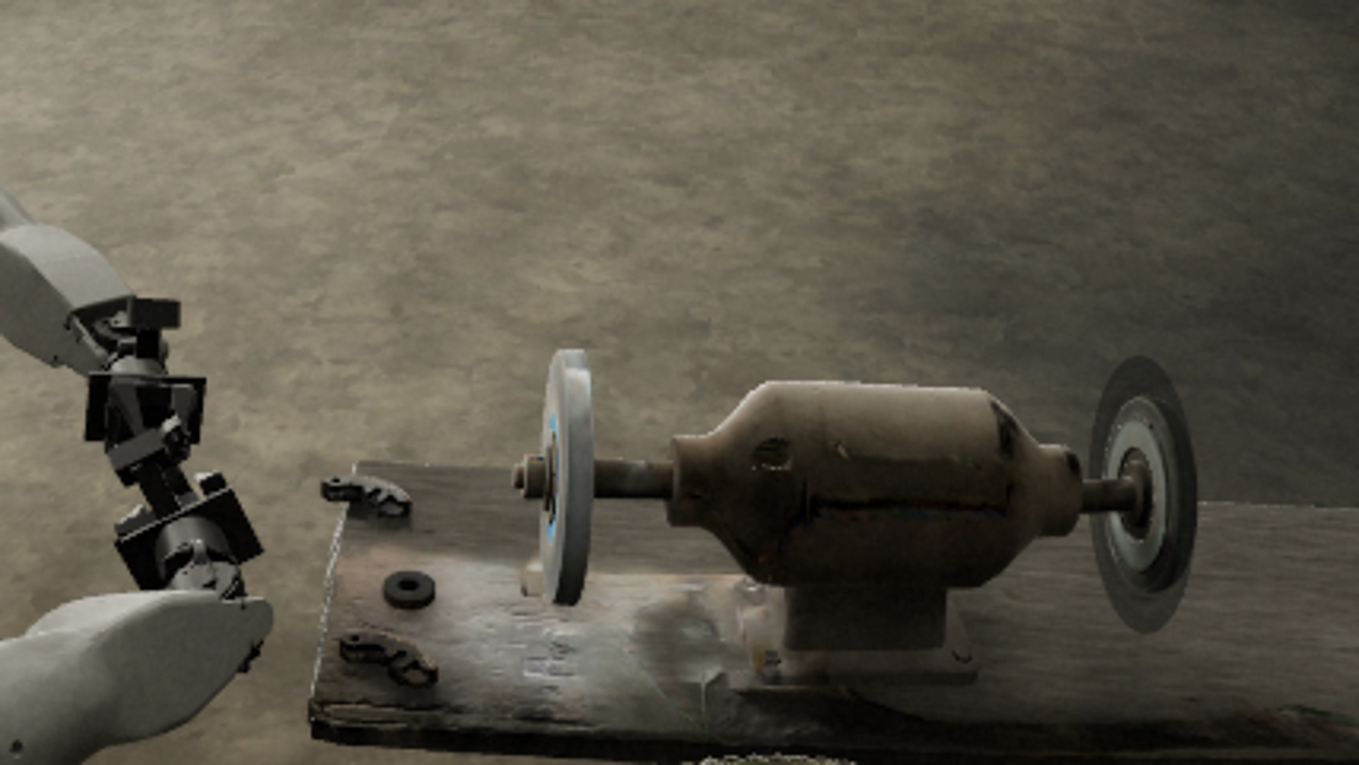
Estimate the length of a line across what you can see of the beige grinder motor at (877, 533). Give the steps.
True size ≈ 29.8 cm
Edge pixels: (708, 533), (1072, 533)
Size in the image = 1072 - 708 = 364 px
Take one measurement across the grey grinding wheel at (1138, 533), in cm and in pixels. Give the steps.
True size ≈ 22.7 cm
Edge pixels: (1138, 356), (1138, 630)
Size in the image = 630 - 356 = 274 px
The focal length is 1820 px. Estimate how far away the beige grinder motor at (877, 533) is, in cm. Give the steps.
Depth = focal length · true size / size in the image = 1820 · 29.8 / 364 = 149.0 cm
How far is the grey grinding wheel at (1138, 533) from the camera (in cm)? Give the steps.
Depth = focal length · true size / size in the image = 1820 · 22.7 / 274 = 150.8 cm
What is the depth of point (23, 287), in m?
1.70
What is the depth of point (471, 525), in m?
1.69
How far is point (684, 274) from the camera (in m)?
3.24
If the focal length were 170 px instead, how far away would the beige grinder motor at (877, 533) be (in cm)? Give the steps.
Depth = focal length · true size / size in the image = 170 · 29.8 / 364 = 13.9 cm
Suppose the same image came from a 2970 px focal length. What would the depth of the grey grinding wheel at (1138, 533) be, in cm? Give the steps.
Depth = focal length · true size / size in the image = 2970 · 22.7 / 274 = 246.1 cm
